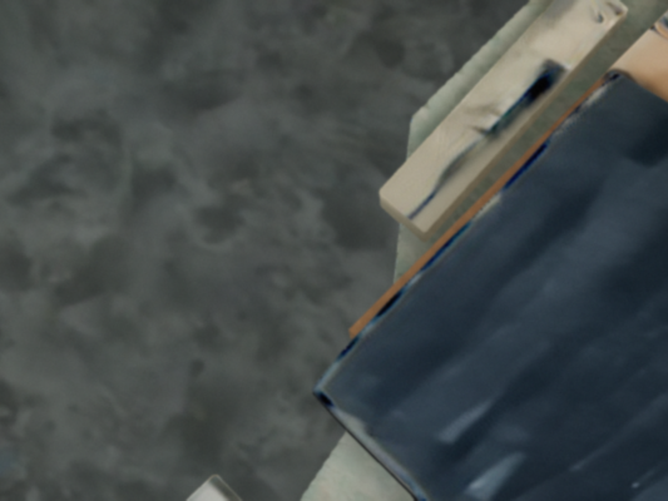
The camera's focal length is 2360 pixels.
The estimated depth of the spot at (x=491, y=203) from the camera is 108.6 centimetres.
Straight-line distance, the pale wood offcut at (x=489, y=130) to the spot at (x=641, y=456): 18.2 centimetres.
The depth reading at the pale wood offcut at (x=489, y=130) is 111.8 centimetres.
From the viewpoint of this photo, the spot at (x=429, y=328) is 106.6 centimetres away.
